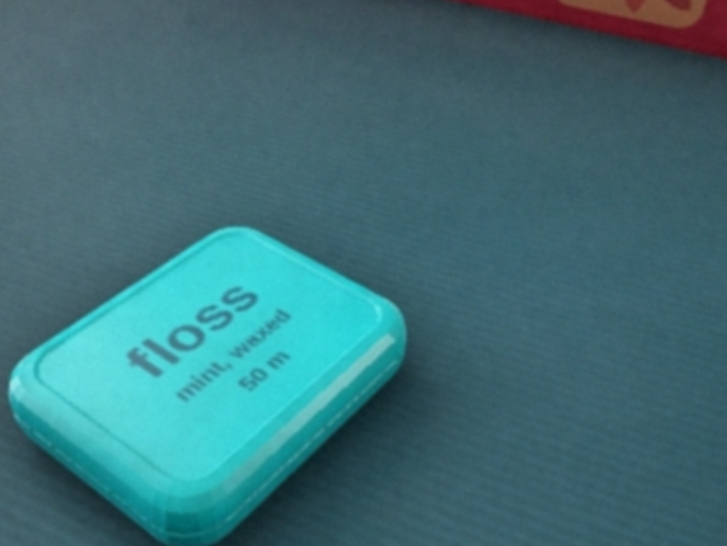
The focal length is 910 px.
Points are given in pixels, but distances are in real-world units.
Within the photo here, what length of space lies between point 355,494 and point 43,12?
18.1 centimetres

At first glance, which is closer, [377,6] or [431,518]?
[431,518]

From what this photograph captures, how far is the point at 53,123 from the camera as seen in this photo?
0.676 feet

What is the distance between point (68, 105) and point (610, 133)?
0.127 meters

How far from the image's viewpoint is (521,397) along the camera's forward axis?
5.81 inches

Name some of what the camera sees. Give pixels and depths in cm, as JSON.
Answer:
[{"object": "teal dental floss case", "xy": [222, 341], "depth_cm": 13.7}]

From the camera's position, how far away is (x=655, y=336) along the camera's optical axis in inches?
6.29

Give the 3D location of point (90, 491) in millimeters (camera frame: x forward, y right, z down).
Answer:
(130, -40, 32)

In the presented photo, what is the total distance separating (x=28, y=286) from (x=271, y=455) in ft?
0.220

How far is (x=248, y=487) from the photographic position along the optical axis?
12.0 centimetres

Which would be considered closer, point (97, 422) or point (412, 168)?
point (97, 422)

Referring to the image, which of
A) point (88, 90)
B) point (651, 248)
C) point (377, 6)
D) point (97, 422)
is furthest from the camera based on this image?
point (377, 6)

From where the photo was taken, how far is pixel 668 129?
0.213m

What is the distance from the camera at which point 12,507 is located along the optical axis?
5.03 inches

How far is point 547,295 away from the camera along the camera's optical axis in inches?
6.58

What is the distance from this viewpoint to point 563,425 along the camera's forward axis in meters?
0.144

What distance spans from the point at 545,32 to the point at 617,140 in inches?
2.17

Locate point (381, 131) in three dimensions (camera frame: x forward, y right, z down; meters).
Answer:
(0.208, 0.004, -0.033)
